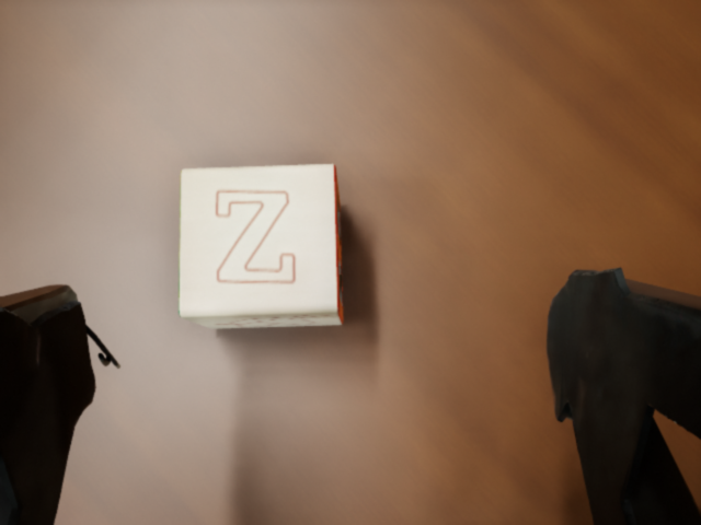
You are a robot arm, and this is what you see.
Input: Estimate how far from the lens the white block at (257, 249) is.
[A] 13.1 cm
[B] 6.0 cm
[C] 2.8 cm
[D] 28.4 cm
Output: [A]
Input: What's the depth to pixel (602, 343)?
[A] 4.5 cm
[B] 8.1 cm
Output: [B]
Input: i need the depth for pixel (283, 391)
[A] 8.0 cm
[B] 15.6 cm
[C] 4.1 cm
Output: [B]
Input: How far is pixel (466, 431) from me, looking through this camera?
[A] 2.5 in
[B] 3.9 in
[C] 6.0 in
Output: [C]
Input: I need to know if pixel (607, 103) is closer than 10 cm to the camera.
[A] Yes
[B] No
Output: [B]
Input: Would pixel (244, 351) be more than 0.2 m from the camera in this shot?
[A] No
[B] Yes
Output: [A]
